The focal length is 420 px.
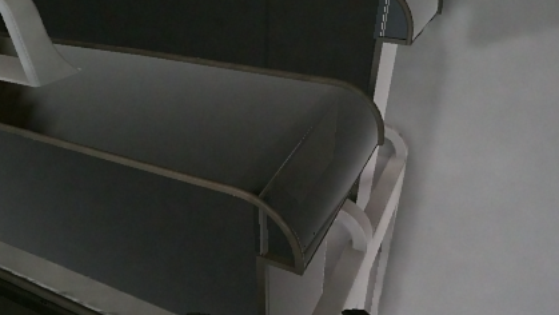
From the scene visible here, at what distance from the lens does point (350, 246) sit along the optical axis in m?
0.20

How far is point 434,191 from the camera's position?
0.910 feet

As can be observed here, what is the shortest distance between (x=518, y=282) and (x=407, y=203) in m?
0.09

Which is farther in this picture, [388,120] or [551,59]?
[388,120]

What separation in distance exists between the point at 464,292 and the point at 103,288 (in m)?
0.26

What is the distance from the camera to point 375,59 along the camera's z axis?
169mm

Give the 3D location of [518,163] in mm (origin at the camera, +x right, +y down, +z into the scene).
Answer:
(139, 4, 248)

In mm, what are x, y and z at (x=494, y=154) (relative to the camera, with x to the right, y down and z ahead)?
(127, -1, 252)

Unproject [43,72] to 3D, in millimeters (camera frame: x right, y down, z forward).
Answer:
(-89, -32, 159)

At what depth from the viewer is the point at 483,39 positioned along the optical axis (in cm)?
22.9

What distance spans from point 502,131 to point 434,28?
71 millimetres

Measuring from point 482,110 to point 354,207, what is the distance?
0.11 metres

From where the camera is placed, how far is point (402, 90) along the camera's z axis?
0.848 ft

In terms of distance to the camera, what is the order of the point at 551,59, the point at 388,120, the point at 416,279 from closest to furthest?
the point at 551,59, the point at 388,120, the point at 416,279

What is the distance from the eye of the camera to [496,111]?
24.1 cm

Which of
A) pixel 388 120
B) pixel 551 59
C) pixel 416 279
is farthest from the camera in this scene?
pixel 416 279

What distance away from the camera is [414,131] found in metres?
0.27

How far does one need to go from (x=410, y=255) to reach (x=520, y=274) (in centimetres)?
7.1

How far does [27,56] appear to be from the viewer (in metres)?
0.15

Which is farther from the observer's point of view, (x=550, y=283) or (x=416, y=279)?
(x=416, y=279)

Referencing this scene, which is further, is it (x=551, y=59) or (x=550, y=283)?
(x=550, y=283)

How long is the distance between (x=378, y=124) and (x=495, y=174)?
0.445 ft

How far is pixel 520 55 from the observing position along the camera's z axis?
0.23 metres
